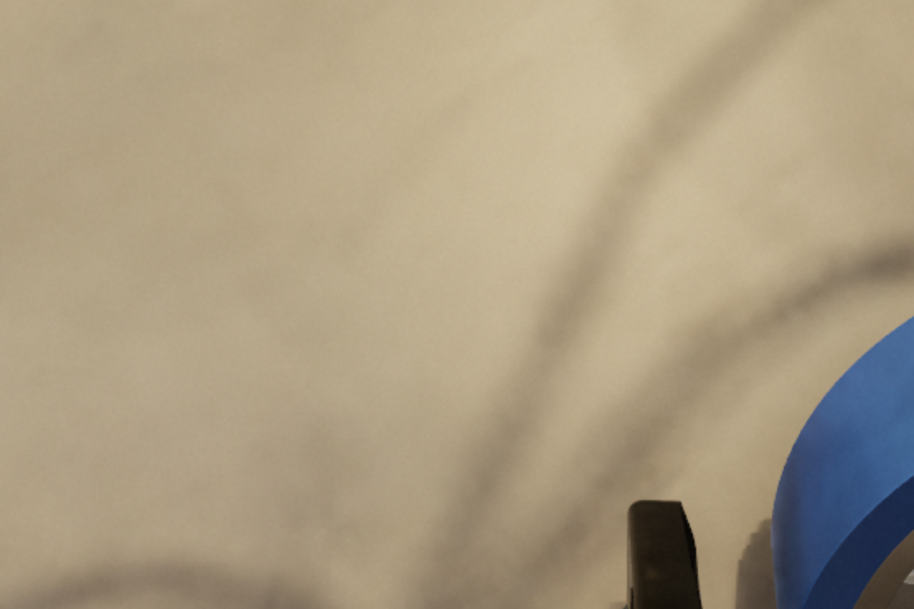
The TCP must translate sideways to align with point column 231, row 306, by 9.3 centimetres to the left.
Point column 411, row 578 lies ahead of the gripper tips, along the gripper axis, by 3.7 centimetres.
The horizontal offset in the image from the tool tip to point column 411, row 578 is 6.0 centimetres to the left.
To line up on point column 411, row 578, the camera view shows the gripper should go down.
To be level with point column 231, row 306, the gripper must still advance 5.5 centimetres.
